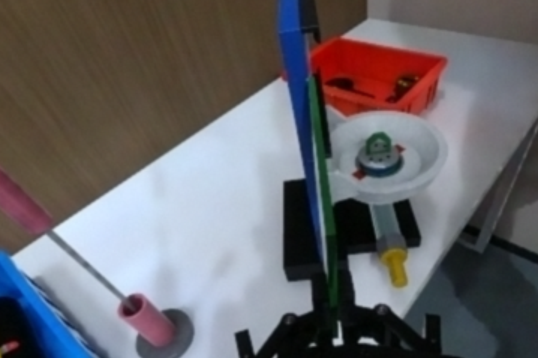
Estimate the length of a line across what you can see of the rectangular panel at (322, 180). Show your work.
True size ≈ 14.9 cm
Opposite edges: (312, 76), (338, 335)
Size in pixels = √((338 - 312)² + (335 - 76)²) = 260 px
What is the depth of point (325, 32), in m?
0.830
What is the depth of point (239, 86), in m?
0.698
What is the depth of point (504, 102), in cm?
60.9
